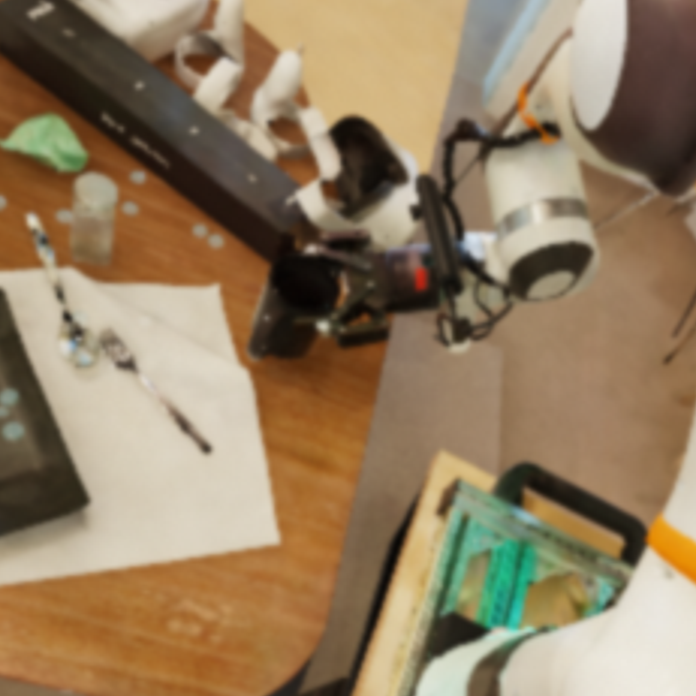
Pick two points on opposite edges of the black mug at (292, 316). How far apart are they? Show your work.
True size ≈ 12.0 cm
Edges: (279, 358), (313, 258)
Apparent size = √((313 − 279)² + (358 − 258)²) = 106 px
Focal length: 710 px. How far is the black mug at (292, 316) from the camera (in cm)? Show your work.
Depth = focal length × true size / apparent size = 710 × 12.0 / 106 = 80.4 cm
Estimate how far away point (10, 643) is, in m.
0.643
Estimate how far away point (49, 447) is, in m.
0.711
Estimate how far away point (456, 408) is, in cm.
197.2
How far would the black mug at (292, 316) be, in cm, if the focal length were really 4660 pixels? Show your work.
Depth = focal length × true size / apparent size = 4660 × 12.0 / 106 = 527.5 cm
